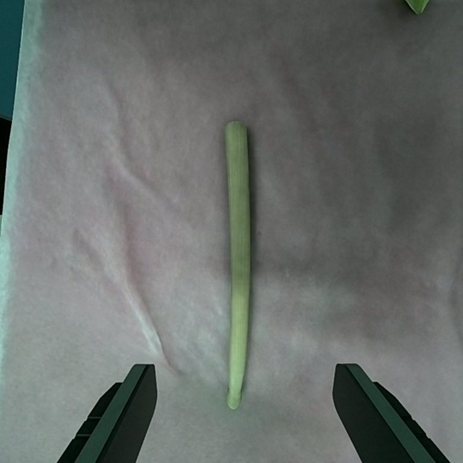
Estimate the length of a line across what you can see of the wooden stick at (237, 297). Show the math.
Actual size ≈ 23.3 cm
Edges: (236, 121), (239, 405)
Size in pixels = √((239 - 236)² + (405 - 121)²) = 284 px
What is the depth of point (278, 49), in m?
0.12
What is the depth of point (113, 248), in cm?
14.3
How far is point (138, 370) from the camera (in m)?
0.06
